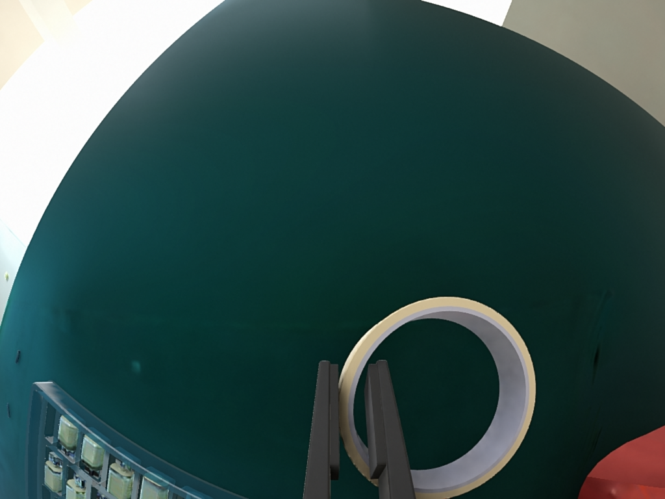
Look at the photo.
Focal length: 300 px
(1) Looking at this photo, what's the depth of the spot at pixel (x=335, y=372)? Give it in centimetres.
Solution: About 11 cm from the camera.
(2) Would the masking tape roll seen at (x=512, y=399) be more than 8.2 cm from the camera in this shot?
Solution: yes
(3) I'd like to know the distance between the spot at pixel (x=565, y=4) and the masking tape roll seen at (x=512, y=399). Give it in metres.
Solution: I'd say 1.05 m.
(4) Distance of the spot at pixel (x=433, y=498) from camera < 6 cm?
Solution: no
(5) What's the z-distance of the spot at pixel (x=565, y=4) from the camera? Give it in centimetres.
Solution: Depth: 49 cm.
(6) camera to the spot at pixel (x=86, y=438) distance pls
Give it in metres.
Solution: 0.14 m or so.
